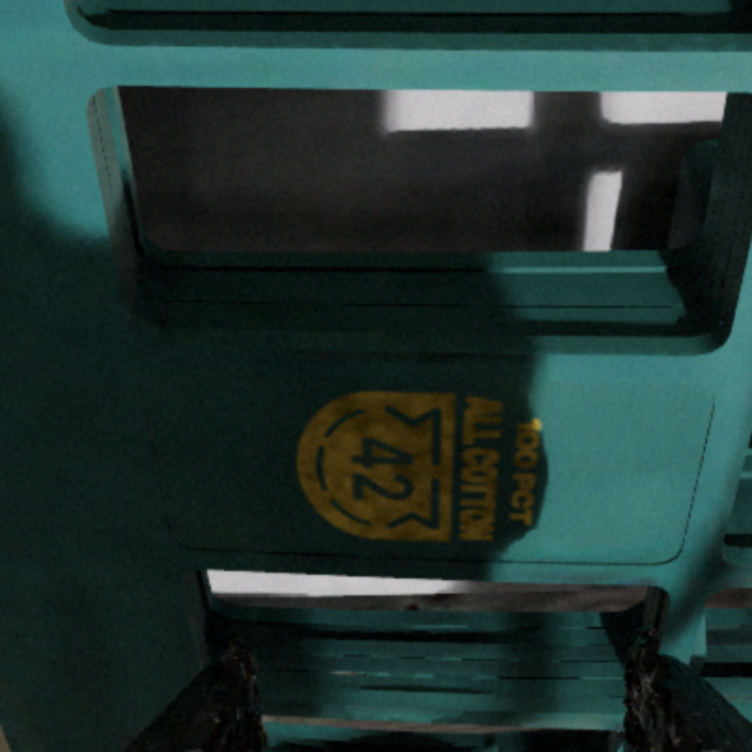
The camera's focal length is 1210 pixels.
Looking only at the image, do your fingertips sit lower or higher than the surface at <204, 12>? lower
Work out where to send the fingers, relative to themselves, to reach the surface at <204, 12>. 2.8 cm left, then 7.9 cm up, then 2.2 cm forward
